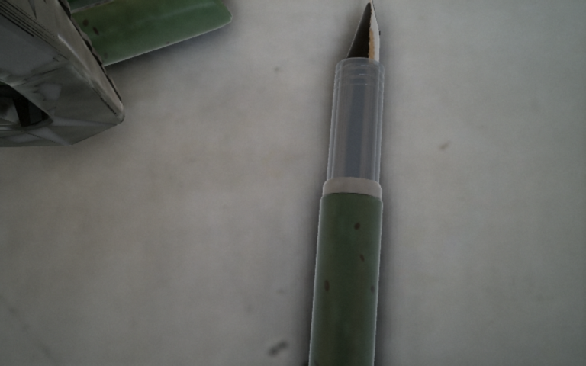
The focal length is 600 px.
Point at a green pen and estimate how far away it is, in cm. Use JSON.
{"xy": [357, 104], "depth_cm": 11.8}
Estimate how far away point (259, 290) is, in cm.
12.4
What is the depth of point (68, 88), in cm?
9.0
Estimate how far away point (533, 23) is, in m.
0.13
